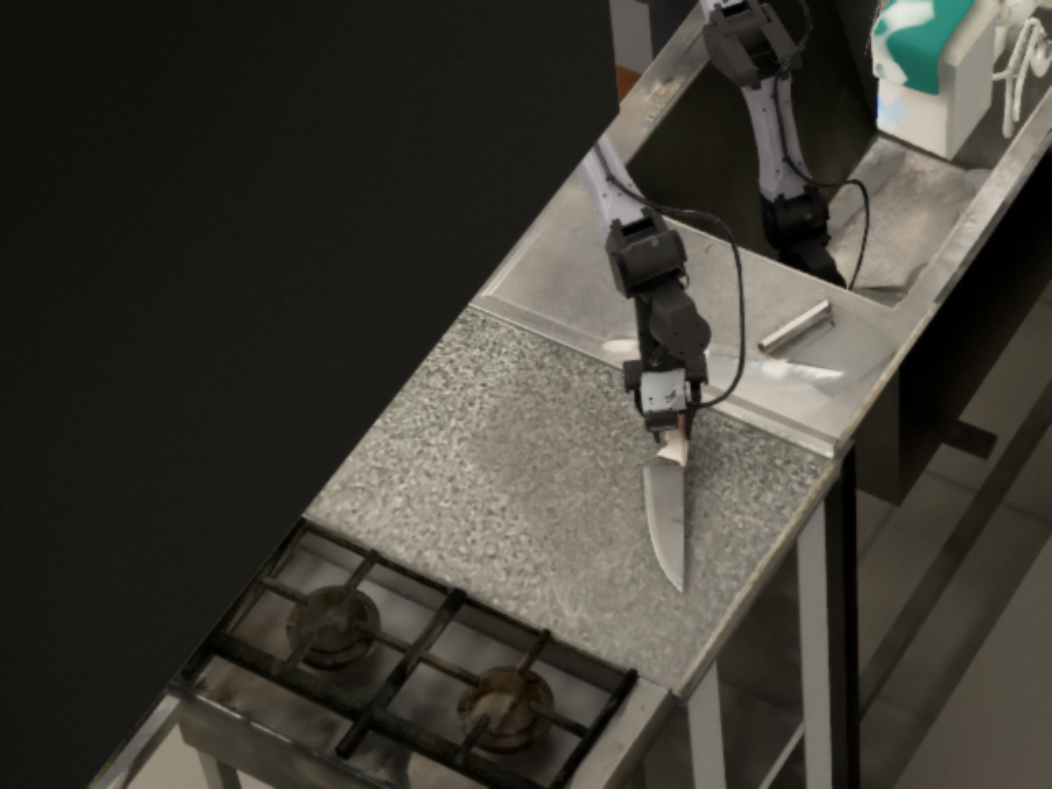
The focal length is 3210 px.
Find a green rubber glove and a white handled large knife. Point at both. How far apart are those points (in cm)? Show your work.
Green rubber glove: at (898, 50), depth ≈ 373.0 cm
White handled large knife: at (668, 541), depth ≈ 388.3 cm
Gap in the image plane ≈ 63.5 cm
Depth gap = 388.3 - 373.0 = 15.3 cm
Distance = sqrt(gap in the image plane^2 + depth gap^2) = sqrt(63.5^2 + 15.3^2) = 65.3 cm
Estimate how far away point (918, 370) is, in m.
4.231
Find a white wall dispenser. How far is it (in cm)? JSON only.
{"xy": [926, 122], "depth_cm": 382.9}
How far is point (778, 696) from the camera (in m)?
4.238
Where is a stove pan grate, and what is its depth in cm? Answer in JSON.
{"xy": [462, 761], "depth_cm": 370.9}
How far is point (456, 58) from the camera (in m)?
2.584
